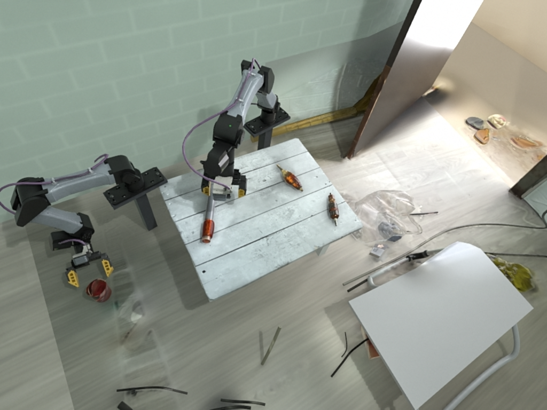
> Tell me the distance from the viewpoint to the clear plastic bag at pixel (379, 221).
approximately 1.53 metres
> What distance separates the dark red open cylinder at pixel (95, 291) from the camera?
approximately 1.28 metres
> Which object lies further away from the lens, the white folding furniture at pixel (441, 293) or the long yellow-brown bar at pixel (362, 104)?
the long yellow-brown bar
